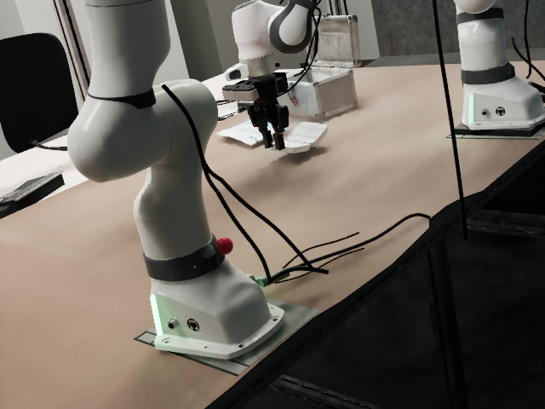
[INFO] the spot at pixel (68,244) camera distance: 5.6 feet
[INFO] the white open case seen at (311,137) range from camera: 6.5 feet
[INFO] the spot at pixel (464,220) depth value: 4.9 feet
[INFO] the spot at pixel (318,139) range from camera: 6.5 feet
